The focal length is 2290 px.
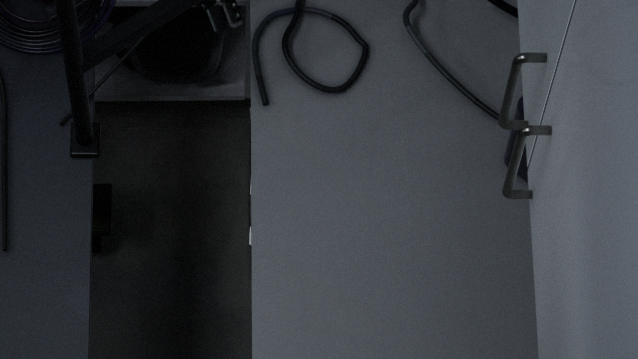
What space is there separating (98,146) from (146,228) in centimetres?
100.8

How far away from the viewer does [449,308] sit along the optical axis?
9.994 ft

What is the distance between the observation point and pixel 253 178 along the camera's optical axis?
3.114 metres

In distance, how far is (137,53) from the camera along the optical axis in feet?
13.014

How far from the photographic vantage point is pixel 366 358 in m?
3.013

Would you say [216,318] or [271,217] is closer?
[271,217]

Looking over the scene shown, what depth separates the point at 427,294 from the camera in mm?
3053

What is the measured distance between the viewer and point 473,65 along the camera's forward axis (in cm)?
319.9

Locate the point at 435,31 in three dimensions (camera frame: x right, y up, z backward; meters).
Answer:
(0.164, 0.209, -3.219)

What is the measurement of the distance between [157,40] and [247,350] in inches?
22.05

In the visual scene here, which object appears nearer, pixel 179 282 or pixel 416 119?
pixel 416 119

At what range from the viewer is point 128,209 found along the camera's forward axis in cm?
408.5

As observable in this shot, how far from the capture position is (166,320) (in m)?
4.000

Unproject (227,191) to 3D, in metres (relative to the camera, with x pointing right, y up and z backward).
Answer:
(-0.164, -0.022, -4.106)

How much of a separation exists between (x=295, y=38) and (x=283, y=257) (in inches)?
13.05

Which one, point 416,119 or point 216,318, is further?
point 216,318

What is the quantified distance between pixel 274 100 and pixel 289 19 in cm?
12.9

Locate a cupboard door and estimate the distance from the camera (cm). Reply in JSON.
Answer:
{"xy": [539, 29], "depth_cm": 248.7}
